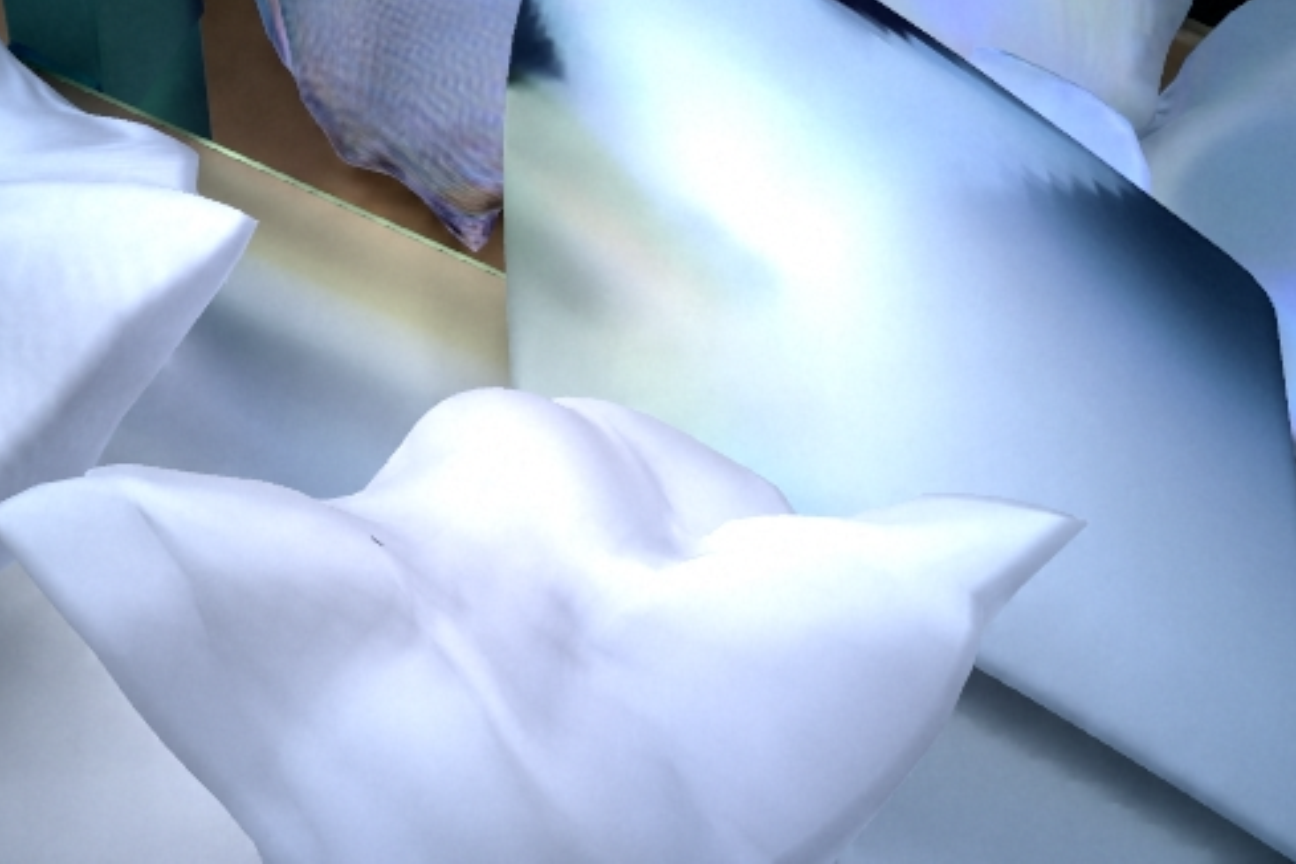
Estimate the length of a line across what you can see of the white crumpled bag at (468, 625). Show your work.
Physical span ≈ 21.6 cm
Edge pixels: (71, 625), (987, 625)
Apparent span = 987 - 71 = 916 px
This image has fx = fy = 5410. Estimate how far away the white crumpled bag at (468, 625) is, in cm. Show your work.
Distance = focal length * physical span / apparent span = 5410 * 21.6 / 916 = 127.6 cm
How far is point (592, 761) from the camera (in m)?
1.290
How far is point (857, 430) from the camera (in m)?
1.484
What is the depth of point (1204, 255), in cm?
151.1
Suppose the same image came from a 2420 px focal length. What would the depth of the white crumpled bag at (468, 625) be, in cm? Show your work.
Distance = focal length * physical span / apparent span = 2420 * 21.6 / 916 = 57.1 cm
